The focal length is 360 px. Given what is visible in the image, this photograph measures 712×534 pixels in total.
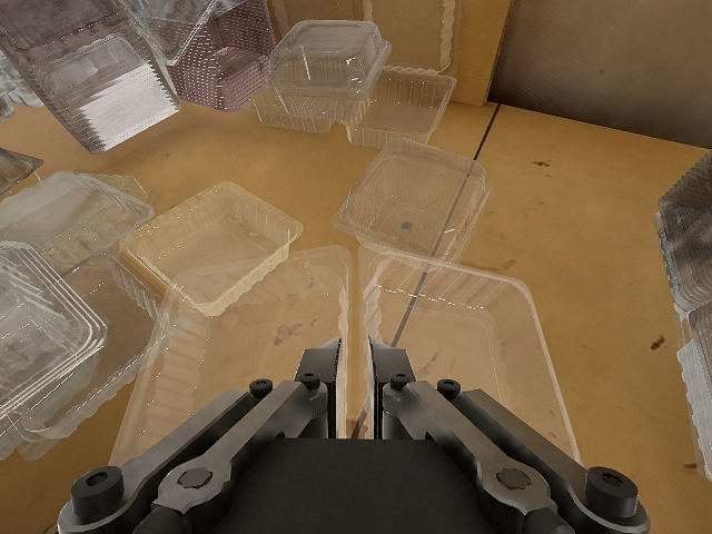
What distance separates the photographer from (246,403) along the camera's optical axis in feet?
0.282

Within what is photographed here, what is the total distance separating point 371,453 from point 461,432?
0.062 feet

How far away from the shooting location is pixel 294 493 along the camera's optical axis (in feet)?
0.209

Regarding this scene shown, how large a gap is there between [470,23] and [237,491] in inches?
16.82

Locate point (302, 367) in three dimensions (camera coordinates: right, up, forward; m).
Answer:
(-0.018, -0.033, 0.119)

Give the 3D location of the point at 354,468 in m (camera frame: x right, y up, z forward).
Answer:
(0.000, -0.039, 0.070)

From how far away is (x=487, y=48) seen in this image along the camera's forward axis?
14.41 inches

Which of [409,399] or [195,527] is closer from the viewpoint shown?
[195,527]

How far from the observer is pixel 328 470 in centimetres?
6.9

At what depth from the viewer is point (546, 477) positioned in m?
0.062

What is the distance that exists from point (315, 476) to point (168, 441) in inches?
1.13

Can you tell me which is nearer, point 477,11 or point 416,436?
point 416,436

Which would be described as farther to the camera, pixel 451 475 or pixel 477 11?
pixel 477 11

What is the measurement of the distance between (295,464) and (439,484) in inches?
1.09

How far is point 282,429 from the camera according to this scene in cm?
8.1

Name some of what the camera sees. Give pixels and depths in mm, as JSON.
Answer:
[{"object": "closed round-cornered container", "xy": [433, 209], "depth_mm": 250}, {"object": "clear container", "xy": [139, 194], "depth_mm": 335}]

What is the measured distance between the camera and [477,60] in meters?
0.379

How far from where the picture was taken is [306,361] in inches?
4.87
